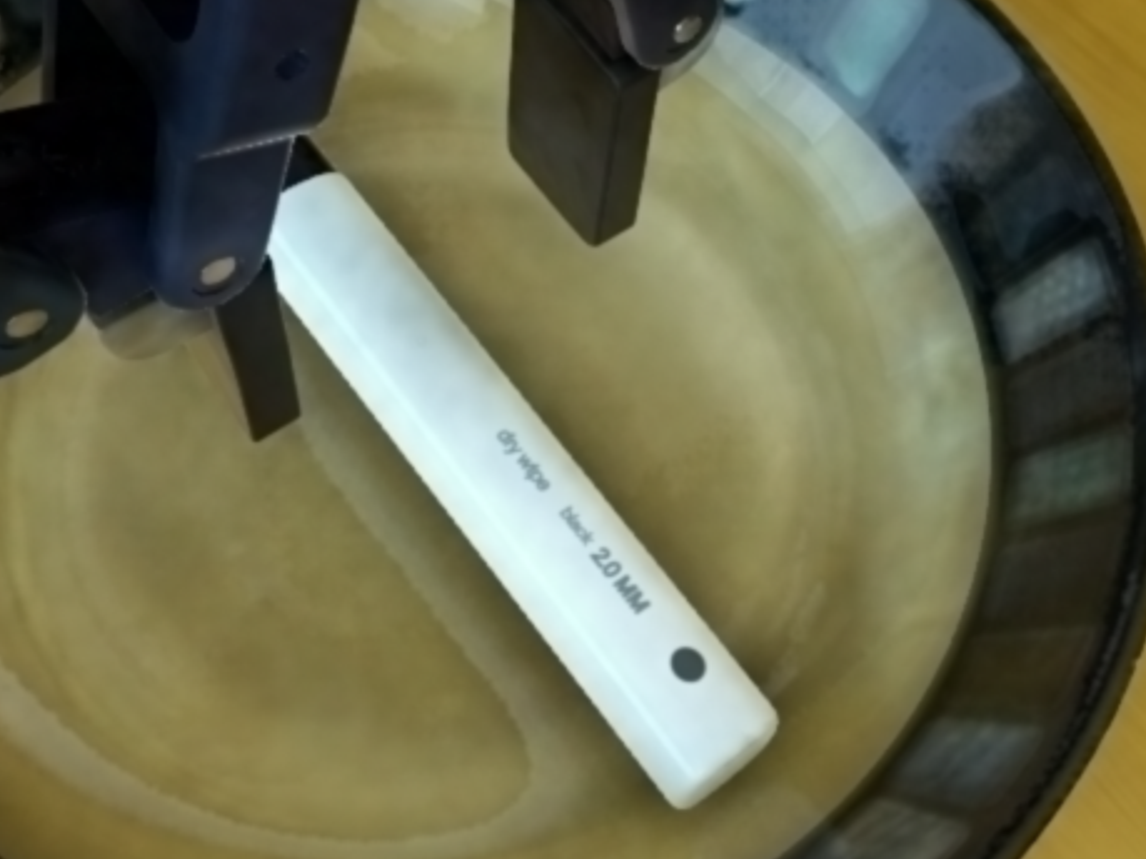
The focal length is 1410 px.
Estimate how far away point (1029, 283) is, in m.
0.210
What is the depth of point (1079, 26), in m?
0.309
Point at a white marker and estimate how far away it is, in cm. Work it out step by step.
Position in the image: (325, 240)
Edges: (458, 524), (558, 443)
Size in the image = √((558 − 458)² + (524 − 443)²) = 129 px
Actual size ≈ 1.8 cm
Distance = focal length × actual size ÷ size in the image = 1410 × 1.8 ÷ 129 = 19.7 cm
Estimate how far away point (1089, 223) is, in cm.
20.3
